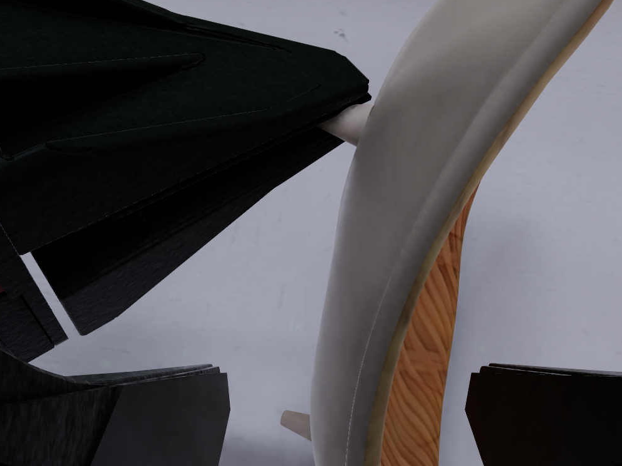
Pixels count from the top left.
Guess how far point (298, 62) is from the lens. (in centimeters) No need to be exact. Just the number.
14
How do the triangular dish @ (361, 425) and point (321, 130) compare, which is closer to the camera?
triangular dish @ (361, 425)
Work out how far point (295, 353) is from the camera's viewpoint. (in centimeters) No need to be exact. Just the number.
31
